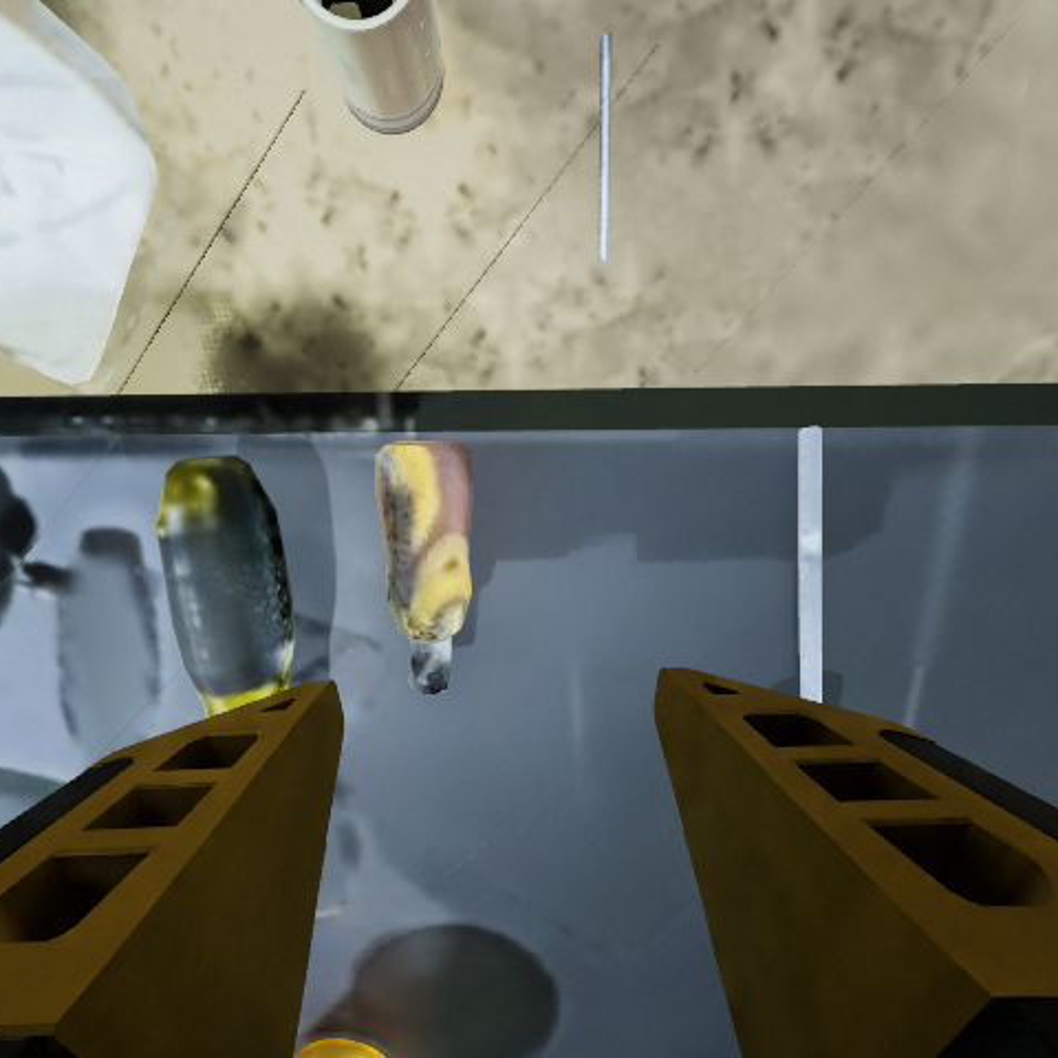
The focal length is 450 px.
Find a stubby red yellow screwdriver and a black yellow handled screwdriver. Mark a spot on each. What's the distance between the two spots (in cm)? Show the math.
Stubby red yellow screwdriver: at (408, 486), depth ≈ 12.3 cm
Black yellow handled screwdriver: at (230, 602), depth ≈ 13.3 cm
Gap across the image ≈ 6.4 cm
Depth gap = 13.3 − 12.3 = 1.0 cm
Total distance = √(gap across the image² + depth gap²) = √(6.4² + 1.0²) = 6.5 cm
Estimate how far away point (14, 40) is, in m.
0.227
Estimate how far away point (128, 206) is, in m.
0.255
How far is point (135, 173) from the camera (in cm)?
25.0
